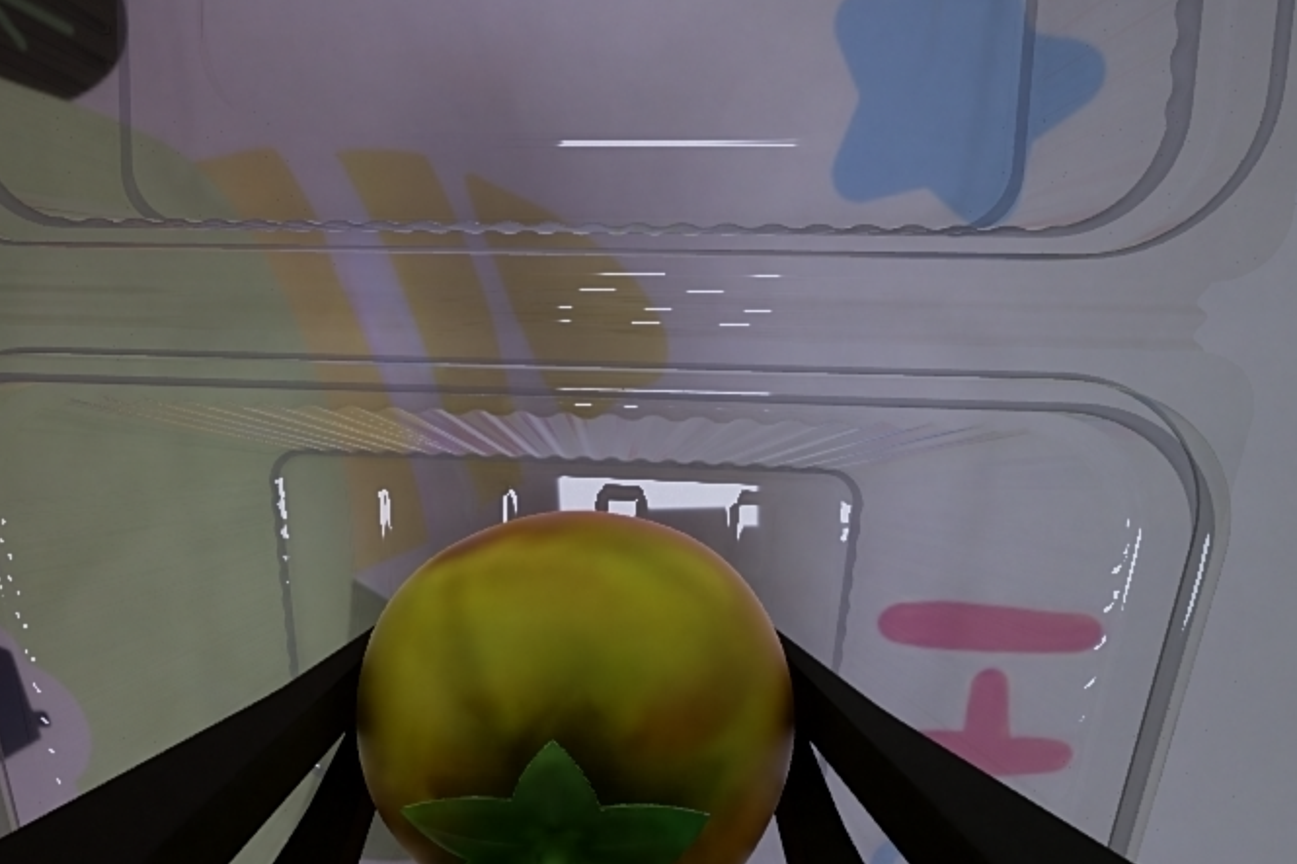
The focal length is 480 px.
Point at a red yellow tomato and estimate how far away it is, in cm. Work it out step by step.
Location: (617, 652)
Endpoints: (374, 802), (793, 698)
Span in the image = √((793 - 374)² + (802 - 698)²) = 432 px
Physical span ≈ 6.2 cm
Distance = focal length · physical span / span in the image = 480 · 6.2 / 432 = 6.9 cm
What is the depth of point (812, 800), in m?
0.083
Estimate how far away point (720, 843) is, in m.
0.065
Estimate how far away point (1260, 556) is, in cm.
12.5
